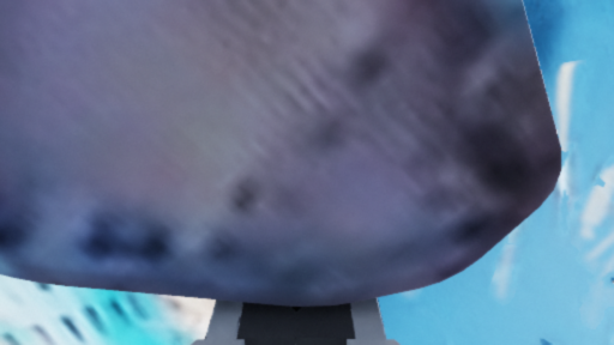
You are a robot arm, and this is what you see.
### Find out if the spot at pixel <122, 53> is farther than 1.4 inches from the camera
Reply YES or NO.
YES

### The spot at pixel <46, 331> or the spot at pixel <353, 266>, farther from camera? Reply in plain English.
The farther one is the spot at pixel <46, 331>.

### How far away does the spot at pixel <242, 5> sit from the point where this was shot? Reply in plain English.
2.4 inches or so.

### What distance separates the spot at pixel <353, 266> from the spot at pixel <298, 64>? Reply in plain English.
Just about 1.4 inches.

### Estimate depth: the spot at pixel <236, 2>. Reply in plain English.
I'd estimate 2.4 inches.

